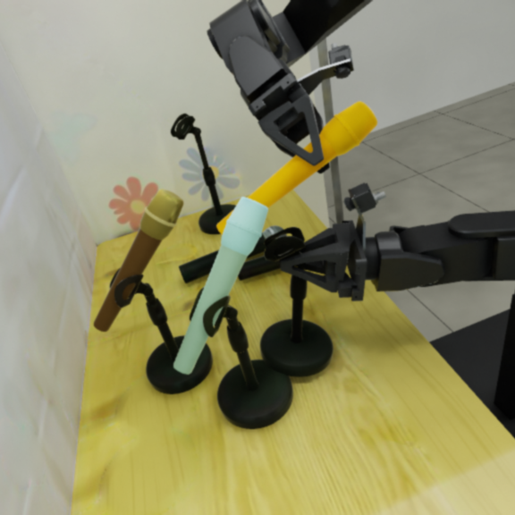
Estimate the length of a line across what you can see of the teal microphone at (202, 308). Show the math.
True size ≈ 21.7 cm
Edge pixels: (173, 366), (257, 202)
Size in pixels = √((257 - 173)² + (366 - 202)²) = 184 px
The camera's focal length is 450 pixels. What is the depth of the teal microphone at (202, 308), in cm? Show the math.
Depth = focal length · true size / size in pixels = 450 · 21.7 / 184 = 53.1 cm
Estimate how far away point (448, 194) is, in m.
2.25
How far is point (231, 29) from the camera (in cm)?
59.4
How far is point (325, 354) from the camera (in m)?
0.65
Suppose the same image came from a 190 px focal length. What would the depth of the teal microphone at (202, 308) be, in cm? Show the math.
Depth = focal length · true size / size in pixels = 190 · 21.7 / 184 = 22.4 cm
